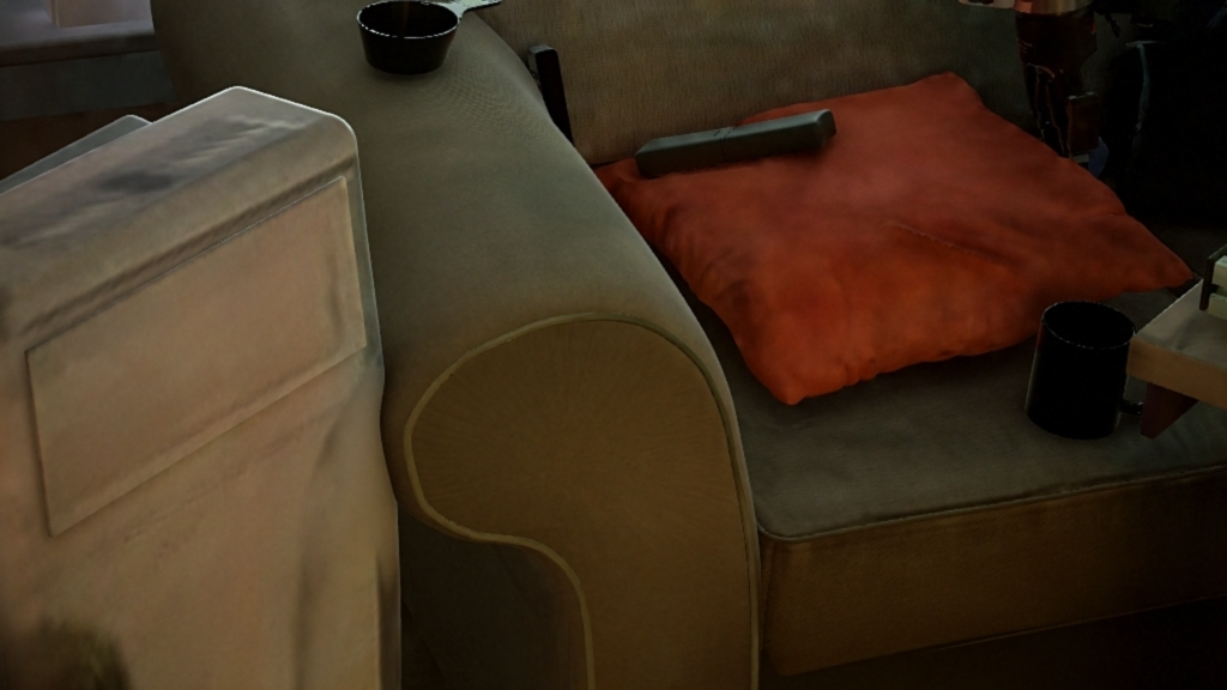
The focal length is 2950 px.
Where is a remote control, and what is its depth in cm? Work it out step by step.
Position in the image: (681, 146)
Edges: (635, 161), (836, 127)
Span in the image = sqrt((836 - 635)^2 + (161 - 127)^2) = 204 px
True span: about 19.3 cm
Distance from the camera = focal length * true span / span in the image = 2950 * 19.3 / 204 = 279.1 cm
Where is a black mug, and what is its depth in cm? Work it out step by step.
Position in the image: (1088, 394)
Edges: (1078, 439), (1103, 304)
Span in the image = sqrt((1103 - 1078)^2 + (439 - 304)^2) = 137 px
True span: about 12.1 cm
Distance from the camera = focal length * true span / span in the image = 2950 * 12.1 / 137 = 260.5 cm
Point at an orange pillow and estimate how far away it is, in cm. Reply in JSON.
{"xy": [974, 215], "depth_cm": 262.6}
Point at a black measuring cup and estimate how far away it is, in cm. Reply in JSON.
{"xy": [412, 28], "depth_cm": 257.1}
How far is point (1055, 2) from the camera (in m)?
2.72
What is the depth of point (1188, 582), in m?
2.59
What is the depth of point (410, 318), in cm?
222.8
